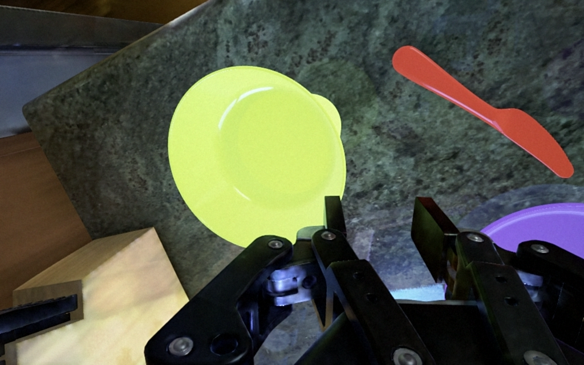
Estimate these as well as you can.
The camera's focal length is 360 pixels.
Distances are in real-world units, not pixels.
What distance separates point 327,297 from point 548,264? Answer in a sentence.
Point 548,264 lies at a distance from point 327,297 of about 68 millimeters.
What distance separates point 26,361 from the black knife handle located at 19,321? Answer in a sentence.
The black knife handle located at 19,321 lies at a distance from point 26,361 of about 32 millimeters.
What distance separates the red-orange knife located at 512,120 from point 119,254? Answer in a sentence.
Point 119,254 lies at a distance from the red-orange knife located at 512,120 of about 395 millimeters.
